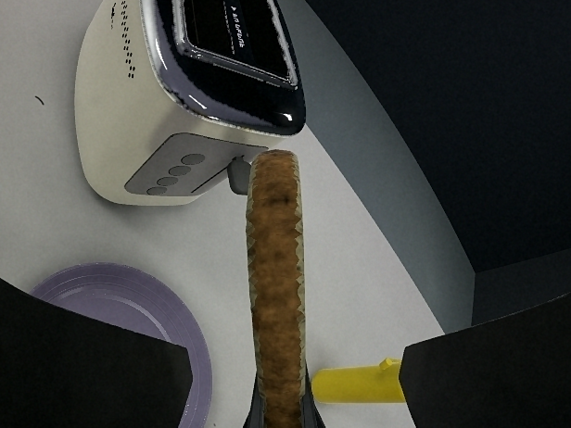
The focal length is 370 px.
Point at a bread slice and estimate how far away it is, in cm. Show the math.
Location: (269, 169)
Endpoints: (250, 307), (304, 304)
Size in pixels = √((304 - 250)² + (307 - 304)²) = 54 px
Actual size ≈ 2.0 cm
Depth = focal length × actual size / size in pixels = 370 × 2.0 / 54 = 13.7 cm
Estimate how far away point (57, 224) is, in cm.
28.7
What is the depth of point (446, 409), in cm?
6.6
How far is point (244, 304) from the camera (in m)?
0.421
